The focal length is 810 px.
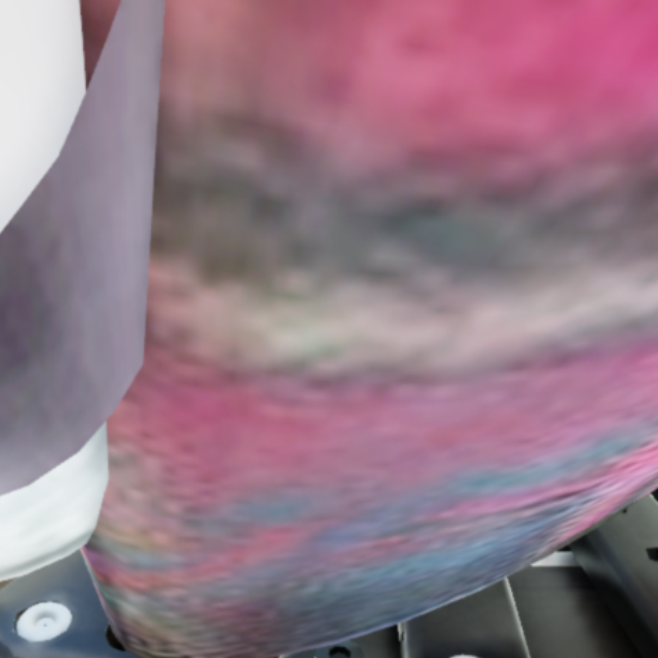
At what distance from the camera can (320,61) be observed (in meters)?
0.020

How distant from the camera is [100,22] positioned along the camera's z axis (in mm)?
19

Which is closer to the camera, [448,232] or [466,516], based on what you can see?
[448,232]

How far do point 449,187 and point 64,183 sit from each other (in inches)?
0.46

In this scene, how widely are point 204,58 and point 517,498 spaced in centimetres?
4.4

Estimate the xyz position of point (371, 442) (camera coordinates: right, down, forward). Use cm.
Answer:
(0.2, 0.6, 4.2)

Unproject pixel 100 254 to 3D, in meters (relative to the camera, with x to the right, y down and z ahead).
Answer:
(-0.006, -0.002, 0.022)

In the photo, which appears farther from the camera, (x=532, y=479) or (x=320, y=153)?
(x=532, y=479)

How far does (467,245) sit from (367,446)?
0.018 m

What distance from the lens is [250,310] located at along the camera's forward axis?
0.098ft

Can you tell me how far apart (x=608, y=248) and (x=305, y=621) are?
5.0 cm

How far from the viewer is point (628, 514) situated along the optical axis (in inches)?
3.95

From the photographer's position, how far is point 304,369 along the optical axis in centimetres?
3.4

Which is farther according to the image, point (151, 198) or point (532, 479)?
point (532, 479)

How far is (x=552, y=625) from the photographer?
9.1cm

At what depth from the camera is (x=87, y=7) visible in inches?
0.74

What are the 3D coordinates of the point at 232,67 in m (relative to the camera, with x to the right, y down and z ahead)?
(-0.002, -0.007, 0.020)

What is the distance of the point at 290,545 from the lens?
0.054m

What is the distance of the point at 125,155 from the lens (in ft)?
0.067

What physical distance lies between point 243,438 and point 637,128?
0.079 ft
